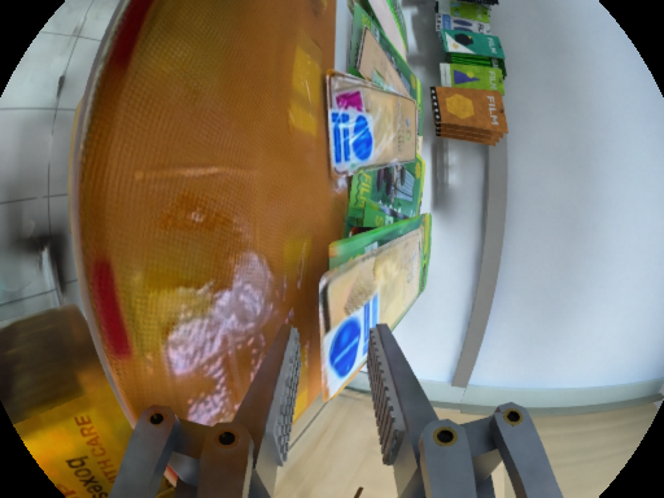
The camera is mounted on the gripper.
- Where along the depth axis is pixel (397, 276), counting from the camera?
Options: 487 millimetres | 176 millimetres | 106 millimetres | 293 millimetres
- 176 millimetres
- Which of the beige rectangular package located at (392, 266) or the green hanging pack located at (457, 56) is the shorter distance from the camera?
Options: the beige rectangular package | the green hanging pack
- the beige rectangular package
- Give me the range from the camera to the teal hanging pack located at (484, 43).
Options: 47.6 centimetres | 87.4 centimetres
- 47.6 centimetres
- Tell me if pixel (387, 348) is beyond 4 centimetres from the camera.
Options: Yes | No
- Yes
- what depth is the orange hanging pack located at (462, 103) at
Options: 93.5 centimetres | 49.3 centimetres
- 49.3 centimetres
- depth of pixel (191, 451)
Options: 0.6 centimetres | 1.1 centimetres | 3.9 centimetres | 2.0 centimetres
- 3.9 centimetres
